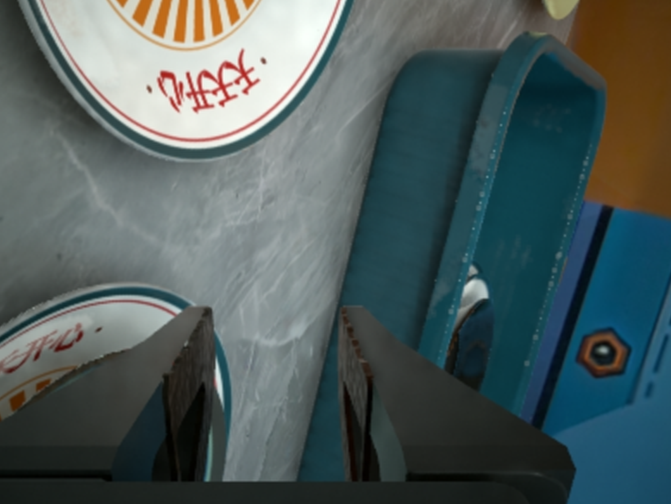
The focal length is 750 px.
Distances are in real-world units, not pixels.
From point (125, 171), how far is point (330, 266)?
176mm

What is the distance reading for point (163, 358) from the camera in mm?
127

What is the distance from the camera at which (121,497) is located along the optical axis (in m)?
0.086

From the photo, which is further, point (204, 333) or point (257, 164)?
point (257, 164)

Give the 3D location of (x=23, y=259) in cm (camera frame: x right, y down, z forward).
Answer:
(-9.8, 0.2, 23.2)

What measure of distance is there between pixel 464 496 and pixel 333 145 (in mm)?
305

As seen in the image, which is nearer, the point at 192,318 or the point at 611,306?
the point at 192,318

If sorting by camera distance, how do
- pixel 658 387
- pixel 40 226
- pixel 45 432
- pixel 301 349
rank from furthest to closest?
1. pixel 658 387
2. pixel 301 349
3. pixel 40 226
4. pixel 45 432

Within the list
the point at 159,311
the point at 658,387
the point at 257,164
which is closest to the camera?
the point at 159,311

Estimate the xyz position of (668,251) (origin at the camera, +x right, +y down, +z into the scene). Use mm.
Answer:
(295, -1, 683)

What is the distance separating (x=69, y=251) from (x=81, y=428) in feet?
0.531

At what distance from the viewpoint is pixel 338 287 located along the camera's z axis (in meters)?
0.433

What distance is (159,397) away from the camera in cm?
11.5

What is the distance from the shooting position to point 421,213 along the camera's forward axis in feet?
1.299

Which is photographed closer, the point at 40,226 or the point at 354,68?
the point at 40,226

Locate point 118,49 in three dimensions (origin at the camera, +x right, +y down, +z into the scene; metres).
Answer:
(-0.067, -0.063, 0.229)

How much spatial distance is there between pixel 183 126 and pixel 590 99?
375mm

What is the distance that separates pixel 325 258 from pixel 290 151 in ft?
0.262

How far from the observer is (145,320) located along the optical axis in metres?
0.267

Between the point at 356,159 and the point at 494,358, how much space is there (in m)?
0.265

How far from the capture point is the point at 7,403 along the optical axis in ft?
0.771

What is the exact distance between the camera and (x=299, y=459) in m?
0.454

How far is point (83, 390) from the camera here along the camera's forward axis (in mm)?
111
